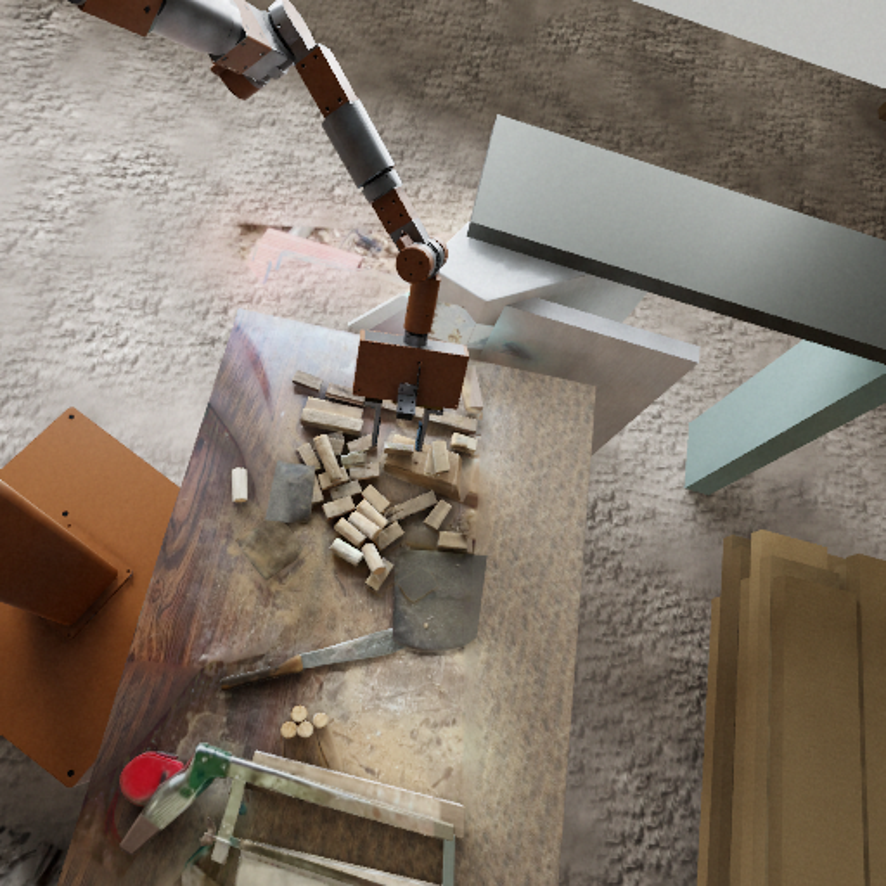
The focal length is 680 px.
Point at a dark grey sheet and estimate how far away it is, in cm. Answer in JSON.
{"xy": [426, 606], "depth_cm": 105.3}
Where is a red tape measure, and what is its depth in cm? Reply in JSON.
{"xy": [141, 767], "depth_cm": 87.9}
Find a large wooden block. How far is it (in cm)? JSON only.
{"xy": [416, 466], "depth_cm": 111.4}
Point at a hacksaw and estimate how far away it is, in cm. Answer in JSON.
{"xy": [205, 774], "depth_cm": 87.8}
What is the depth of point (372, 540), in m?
1.07
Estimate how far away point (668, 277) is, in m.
1.21
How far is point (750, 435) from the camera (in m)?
1.77
